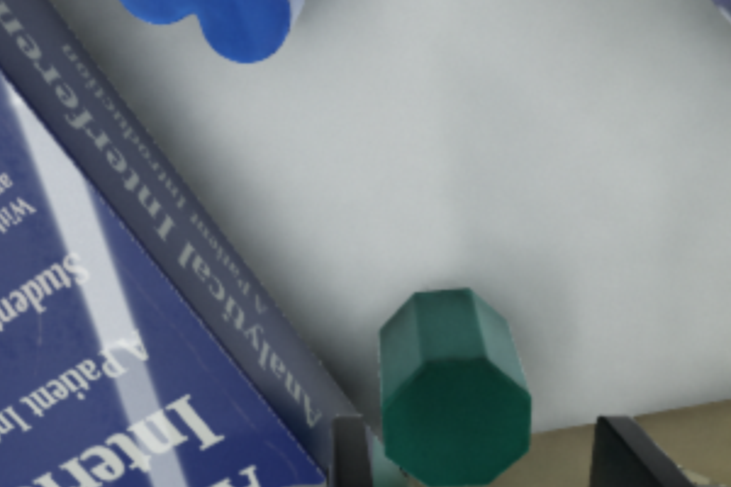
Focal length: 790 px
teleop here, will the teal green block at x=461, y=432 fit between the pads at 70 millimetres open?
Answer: yes
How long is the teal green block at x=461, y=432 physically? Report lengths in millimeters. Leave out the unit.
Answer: 54
